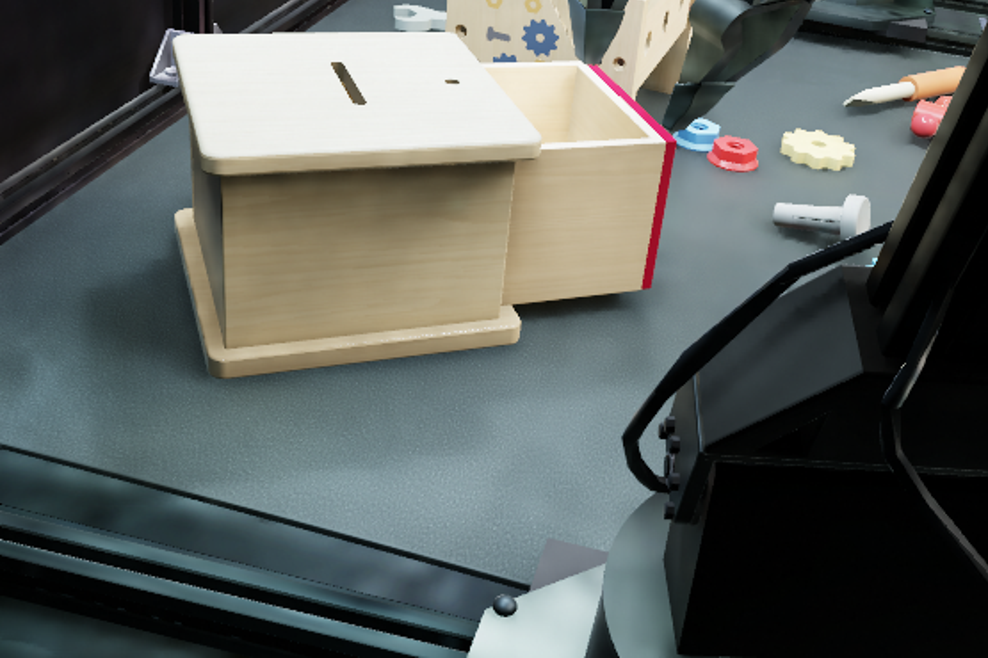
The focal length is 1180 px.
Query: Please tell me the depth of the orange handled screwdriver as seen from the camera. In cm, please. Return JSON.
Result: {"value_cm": 97}
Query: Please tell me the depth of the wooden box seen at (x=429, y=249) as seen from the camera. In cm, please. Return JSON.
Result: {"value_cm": 55}
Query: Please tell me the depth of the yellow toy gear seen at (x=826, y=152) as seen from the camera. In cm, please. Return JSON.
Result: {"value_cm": 84}
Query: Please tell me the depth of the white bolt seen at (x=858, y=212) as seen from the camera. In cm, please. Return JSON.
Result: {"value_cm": 70}
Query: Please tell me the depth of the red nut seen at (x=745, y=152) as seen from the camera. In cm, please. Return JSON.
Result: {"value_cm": 81}
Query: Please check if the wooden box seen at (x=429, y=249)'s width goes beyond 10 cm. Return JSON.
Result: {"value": true}
